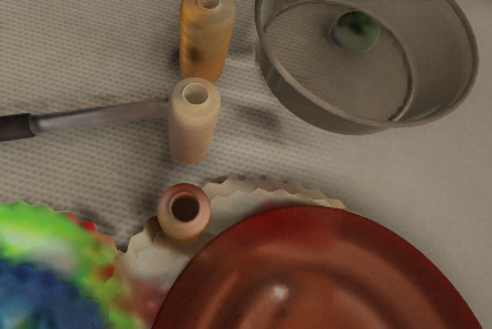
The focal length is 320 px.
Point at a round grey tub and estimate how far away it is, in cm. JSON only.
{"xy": [417, 28], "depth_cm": 20.4}
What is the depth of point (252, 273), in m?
0.141
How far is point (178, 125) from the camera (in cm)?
12.5
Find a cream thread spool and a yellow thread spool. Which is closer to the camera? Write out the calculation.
Cream thread spool: at (194, 113), depth ≈ 11.8 cm
Yellow thread spool: at (217, 20), depth ≈ 13.9 cm
Comparison: 11.8 < 13.9
Answer: cream thread spool
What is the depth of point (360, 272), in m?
0.145
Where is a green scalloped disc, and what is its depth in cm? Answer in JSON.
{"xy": [17, 224], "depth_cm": 14.8}
